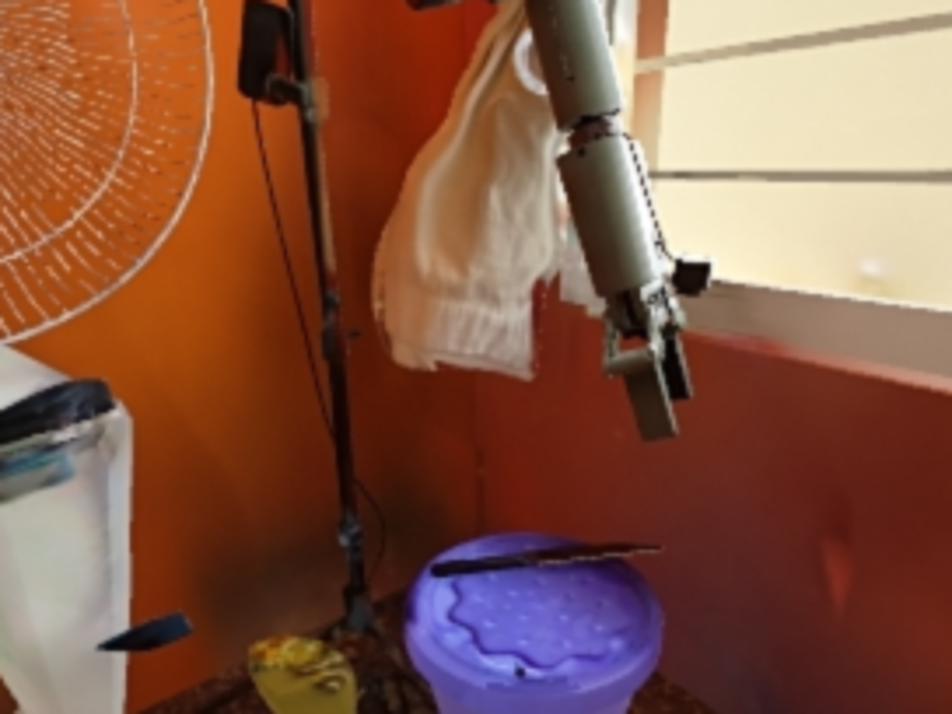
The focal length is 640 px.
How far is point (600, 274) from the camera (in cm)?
41.2
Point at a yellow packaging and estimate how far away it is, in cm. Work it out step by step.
Pixel: (309, 701)
Opposite edges: (259, 689), (357, 689)
Apparent size = 357 - 259 = 98 px
Real size ≈ 9.6 cm
Depth = focal length * real size / apparent size = 640 * 9.6 / 98 = 62.7 cm
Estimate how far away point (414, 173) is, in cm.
69.8
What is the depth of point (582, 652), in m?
0.517
